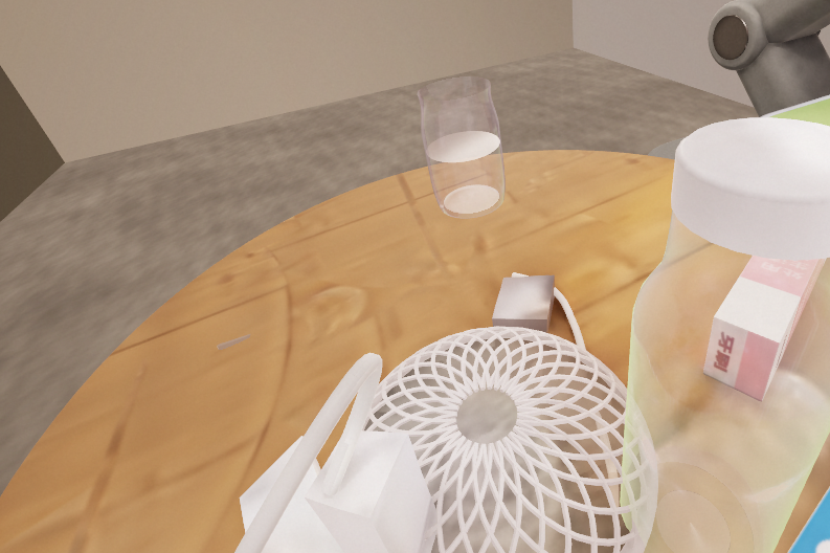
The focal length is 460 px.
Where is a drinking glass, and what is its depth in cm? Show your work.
Position in the image: (461, 190)
Edges: (451, 78), (474, 217)
Apparent size = √((474 - 451)² + (217 - 78)²) = 141 px
True size ≈ 15.2 cm
Depth = focal length · true size / apparent size = 460 · 15.2 / 141 = 49.6 cm
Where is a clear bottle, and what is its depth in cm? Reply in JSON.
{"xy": [767, 358], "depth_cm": 13.0}
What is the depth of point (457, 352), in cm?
33.0
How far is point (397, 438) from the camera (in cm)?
18.7
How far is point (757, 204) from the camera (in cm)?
11.1
